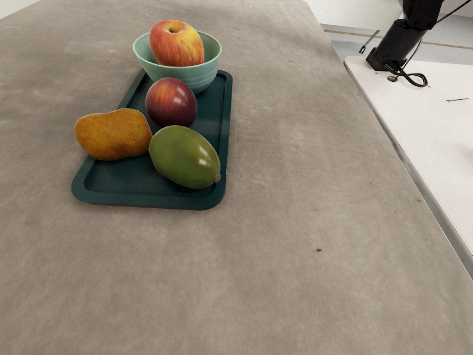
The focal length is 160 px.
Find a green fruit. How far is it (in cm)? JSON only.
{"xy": [183, 164], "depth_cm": 14.6}
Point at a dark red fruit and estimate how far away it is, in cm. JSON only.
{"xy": [166, 93], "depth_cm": 18.1}
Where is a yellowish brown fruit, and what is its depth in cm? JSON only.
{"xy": [103, 142], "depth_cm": 16.2}
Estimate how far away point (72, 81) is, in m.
0.270
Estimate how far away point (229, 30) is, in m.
0.427
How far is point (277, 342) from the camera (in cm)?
12.8
